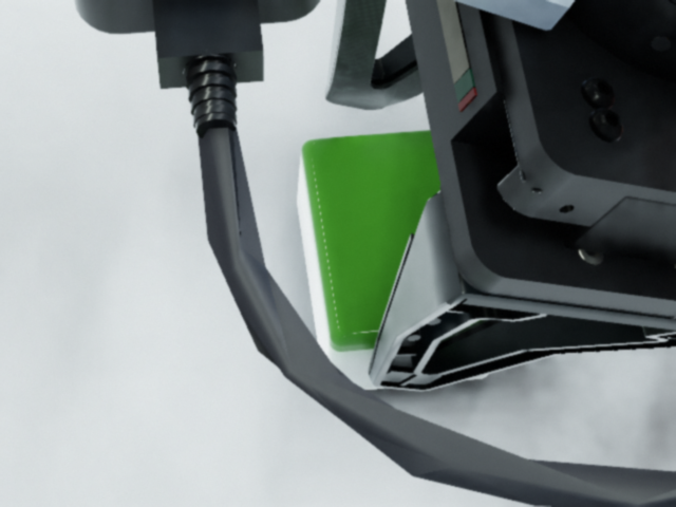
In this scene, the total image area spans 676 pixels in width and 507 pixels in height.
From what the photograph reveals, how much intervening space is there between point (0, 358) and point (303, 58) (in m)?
0.109

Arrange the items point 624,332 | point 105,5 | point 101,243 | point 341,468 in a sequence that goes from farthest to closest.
point 101,243, point 341,468, point 624,332, point 105,5

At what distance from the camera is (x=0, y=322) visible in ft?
1.176

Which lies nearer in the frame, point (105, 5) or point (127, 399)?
point (105, 5)

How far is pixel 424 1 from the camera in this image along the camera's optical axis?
0.279 metres

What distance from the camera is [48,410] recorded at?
1.142ft

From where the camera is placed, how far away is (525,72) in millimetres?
251

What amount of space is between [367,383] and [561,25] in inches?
4.53

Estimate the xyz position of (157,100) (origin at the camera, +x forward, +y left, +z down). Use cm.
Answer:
(39.2, 4.4, -3.7)

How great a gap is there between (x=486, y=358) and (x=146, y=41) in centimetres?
13.2

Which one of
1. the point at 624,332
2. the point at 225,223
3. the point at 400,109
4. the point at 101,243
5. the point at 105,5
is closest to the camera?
the point at 225,223

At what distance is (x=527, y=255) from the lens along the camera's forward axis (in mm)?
261

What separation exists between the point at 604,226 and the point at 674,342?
0.052m

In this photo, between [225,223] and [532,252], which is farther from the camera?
[532,252]

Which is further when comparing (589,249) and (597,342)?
(597,342)

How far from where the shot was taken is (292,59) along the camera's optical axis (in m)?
0.401

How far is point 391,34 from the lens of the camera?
0.408 m

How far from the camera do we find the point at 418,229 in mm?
279

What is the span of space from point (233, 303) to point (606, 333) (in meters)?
0.096

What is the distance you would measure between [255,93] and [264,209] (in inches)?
1.33

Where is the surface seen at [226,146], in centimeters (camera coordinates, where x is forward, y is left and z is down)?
(23.7, 1.6, -1.6)

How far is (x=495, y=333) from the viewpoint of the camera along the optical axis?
1.064 feet

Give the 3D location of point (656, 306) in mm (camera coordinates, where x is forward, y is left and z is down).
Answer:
(273, -54, 9)
